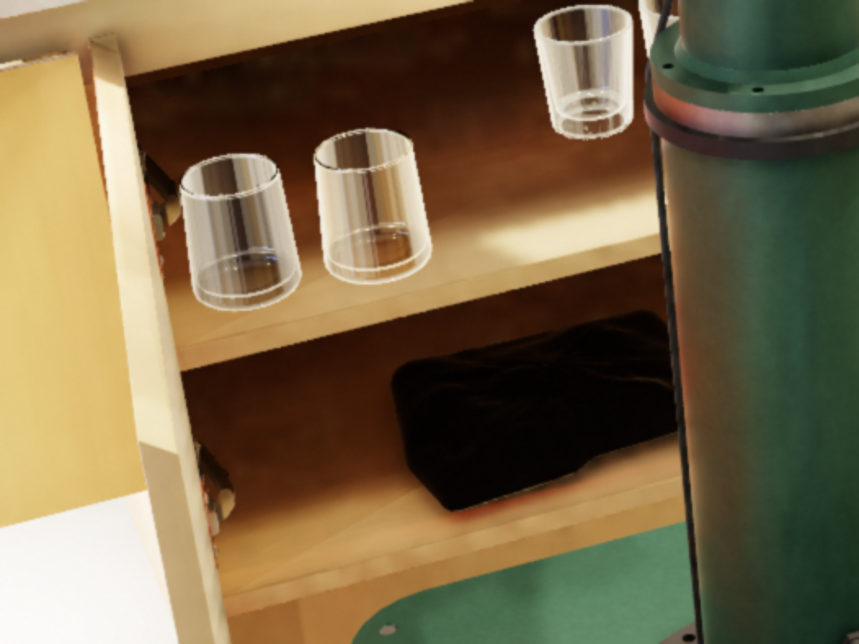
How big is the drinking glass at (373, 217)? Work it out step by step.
Physical size ≈ 11.4 cm
Edges: (365, 129), (380, 282)
Apparent size = √((380 − 365)² + (282 − 129)²) = 154 px
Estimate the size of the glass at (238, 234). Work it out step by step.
Physical size ≈ 11.4 cm
Edges: (226, 155), (251, 308)
Apparent size = √((251 − 226)² + (308 − 155)²) = 155 px
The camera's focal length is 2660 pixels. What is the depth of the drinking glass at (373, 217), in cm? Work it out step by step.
Distance from the camera = focal length × physical size / apparent size = 2660 × 11.4 / 154 = 196.9 cm
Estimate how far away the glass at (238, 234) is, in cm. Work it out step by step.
Distance from the camera = focal length × physical size / apparent size = 2660 × 11.4 / 155 = 195.6 cm
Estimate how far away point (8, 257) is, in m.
1.736
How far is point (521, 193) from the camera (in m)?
1.996
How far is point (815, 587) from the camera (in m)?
1.505
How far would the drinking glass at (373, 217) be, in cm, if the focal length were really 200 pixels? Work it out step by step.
Distance from the camera = focal length × physical size / apparent size = 200 × 11.4 / 154 = 14.8 cm
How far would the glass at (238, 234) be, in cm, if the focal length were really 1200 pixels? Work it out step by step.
Distance from the camera = focal length × physical size / apparent size = 1200 × 11.4 / 155 = 88.3 cm
